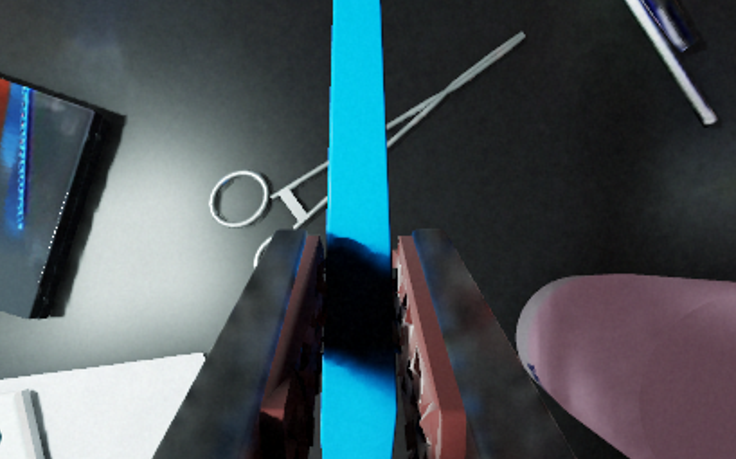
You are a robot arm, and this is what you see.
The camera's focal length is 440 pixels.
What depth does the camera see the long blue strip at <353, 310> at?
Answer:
The long blue strip at <353, 310> sits about 7.3 cm away.
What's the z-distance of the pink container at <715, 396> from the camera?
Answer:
9.2 cm, roughly.
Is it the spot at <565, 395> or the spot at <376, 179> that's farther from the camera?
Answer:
I think the spot at <565, 395>.
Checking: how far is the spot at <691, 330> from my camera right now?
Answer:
Maybe 9.2 cm.
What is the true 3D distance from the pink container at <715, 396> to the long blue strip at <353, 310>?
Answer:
My estimate is 7.8 cm.
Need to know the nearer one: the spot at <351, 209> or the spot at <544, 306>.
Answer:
The spot at <351, 209> sits closer.
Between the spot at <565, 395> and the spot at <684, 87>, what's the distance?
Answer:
That's roughly 11.9 cm.
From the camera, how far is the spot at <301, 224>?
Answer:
Approximately 16.1 cm.
